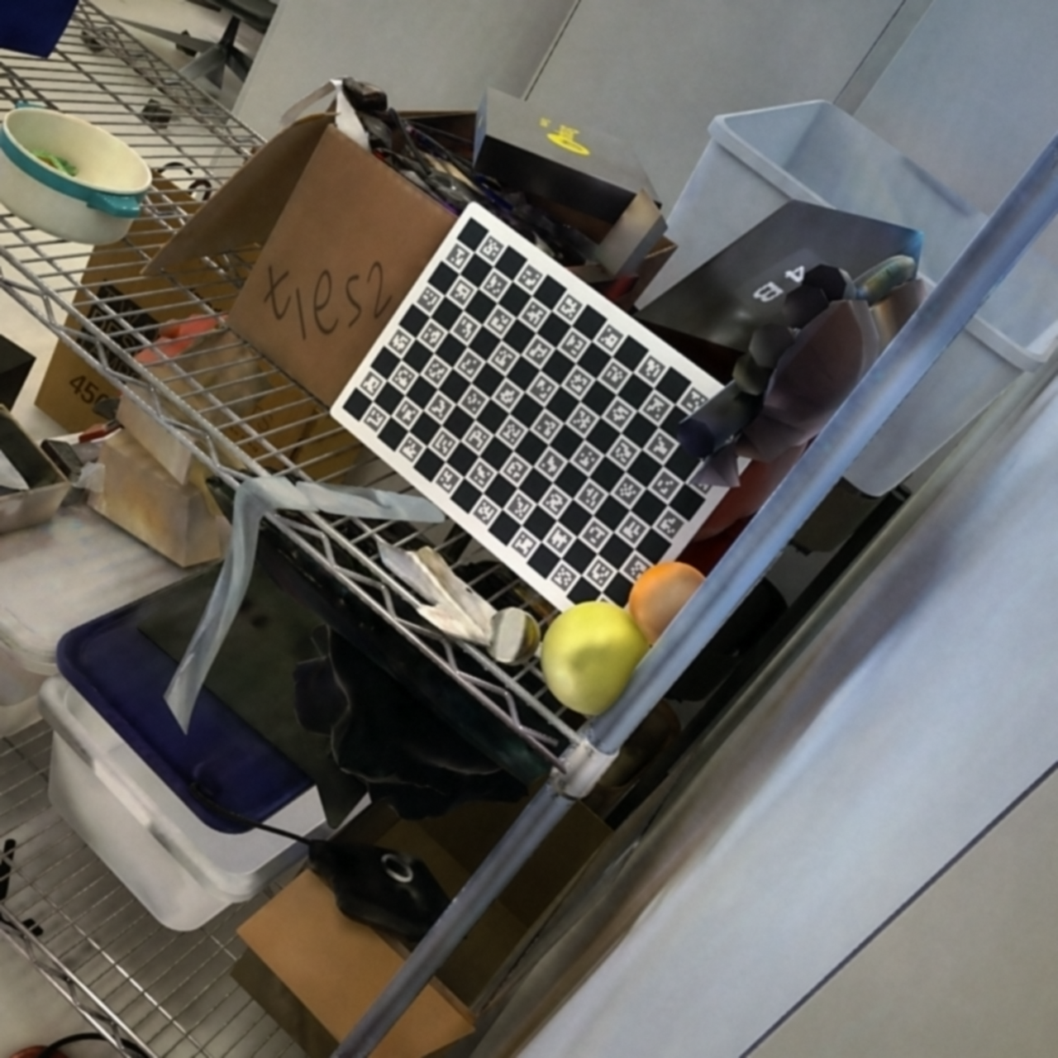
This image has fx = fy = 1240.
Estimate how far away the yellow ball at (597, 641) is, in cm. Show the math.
Physical span ~ 7.9 cm
Edge pixels: (558, 699), (620, 607)
Apparent span = sqrt((620 - 558)**2 + (699 - 607)**2) = 111 px
Distance = focal length * physical span / apparent span = 1240 * 7.9 / 111 = 88.3 cm
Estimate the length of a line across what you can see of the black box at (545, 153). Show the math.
Physical span ~ 17.5 cm
Edge pixels: (475, 126), (658, 197)
Apparent span = sqrt((658 - 475)**2 + (197 - 126)**2) = 196 px
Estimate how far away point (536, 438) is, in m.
0.932
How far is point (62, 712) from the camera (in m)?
1.228
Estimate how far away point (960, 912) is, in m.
0.302
